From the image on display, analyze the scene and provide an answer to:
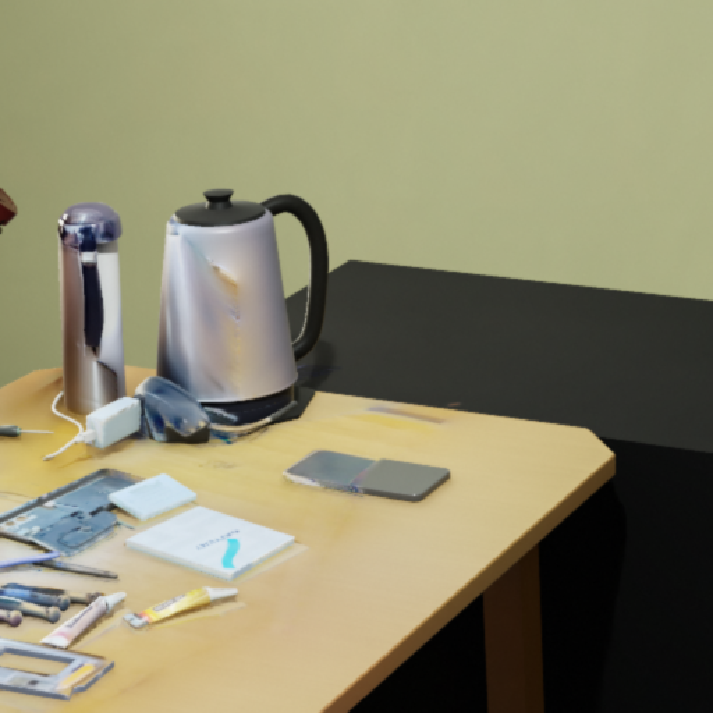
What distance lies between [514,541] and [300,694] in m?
0.352

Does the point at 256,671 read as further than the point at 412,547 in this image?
No

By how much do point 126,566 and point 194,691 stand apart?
0.911 ft

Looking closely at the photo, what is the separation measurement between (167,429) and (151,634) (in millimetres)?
455

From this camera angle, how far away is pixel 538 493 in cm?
259.5

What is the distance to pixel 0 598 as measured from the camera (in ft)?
7.888

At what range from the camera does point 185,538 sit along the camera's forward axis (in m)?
2.522

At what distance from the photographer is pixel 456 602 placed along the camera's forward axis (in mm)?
2390

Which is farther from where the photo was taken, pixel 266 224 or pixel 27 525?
pixel 266 224

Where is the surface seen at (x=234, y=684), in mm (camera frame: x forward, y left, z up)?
(2243, 103, -276)

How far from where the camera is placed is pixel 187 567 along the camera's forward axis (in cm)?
247.6

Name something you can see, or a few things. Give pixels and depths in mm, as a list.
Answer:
- phone battery (141, 496): 2616 mm
- tumbler (99, 266): 2817 mm
- white flat box (208, 547): 2497 mm
- dark grey phone (312, 471): 2658 mm
- steel electric kettle (213, 302): 2755 mm

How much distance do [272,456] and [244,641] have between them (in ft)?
1.420

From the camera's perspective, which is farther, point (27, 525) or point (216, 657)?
point (27, 525)

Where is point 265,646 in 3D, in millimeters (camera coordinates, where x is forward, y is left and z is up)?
(2308, 79, -252)

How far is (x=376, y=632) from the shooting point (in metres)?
2.321

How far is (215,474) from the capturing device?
8.826 ft

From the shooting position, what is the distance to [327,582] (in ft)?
7.960
